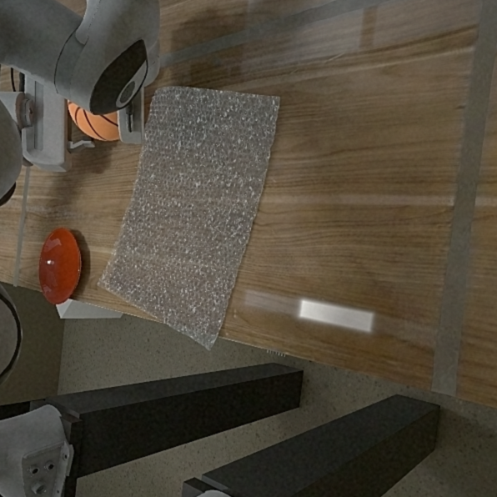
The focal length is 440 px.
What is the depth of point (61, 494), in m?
0.892
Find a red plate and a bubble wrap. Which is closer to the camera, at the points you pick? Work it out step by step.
Red plate: pixel (67, 274), depth ≈ 95.0 cm
Bubble wrap: pixel (174, 273), depth ≈ 75.6 cm
Depths: 75.6 < 95.0
Answer: bubble wrap
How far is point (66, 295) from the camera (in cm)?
93.6
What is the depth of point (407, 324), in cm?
52.5
